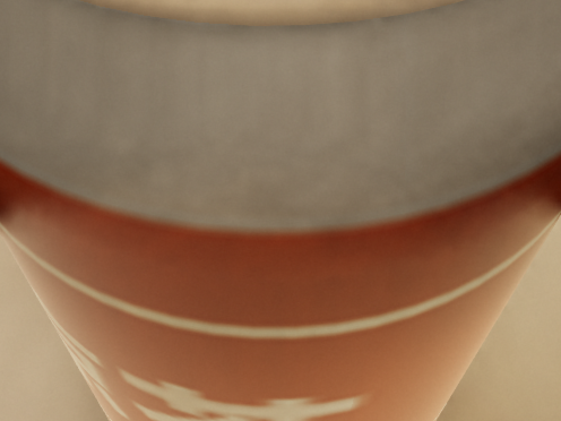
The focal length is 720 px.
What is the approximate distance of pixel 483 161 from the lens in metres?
0.044

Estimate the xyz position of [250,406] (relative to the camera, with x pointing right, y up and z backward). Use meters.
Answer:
(-0.003, -0.019, -0.071)

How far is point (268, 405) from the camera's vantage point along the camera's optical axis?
0.070m

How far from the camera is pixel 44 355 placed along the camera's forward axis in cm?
14.8

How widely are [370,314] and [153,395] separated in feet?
0.100

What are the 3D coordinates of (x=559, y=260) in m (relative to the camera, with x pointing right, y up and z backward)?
(0.062, -0.011, -0.163)

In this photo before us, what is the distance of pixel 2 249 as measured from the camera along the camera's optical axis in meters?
0.162

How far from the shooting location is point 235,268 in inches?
1.89

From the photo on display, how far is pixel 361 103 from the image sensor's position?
0.040m

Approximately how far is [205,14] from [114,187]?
0.043 ft

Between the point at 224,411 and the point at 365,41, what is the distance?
0.047m

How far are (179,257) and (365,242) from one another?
0.041 feet

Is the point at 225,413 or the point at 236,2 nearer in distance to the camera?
the point at 236,2

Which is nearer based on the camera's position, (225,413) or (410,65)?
(410,65)

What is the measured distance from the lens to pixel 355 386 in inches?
2.70

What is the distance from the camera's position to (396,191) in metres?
0.044

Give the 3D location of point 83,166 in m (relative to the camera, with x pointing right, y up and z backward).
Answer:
(-0.012, 0.003, -0.044)

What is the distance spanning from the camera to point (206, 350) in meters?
0.060

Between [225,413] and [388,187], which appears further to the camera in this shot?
[225,413]
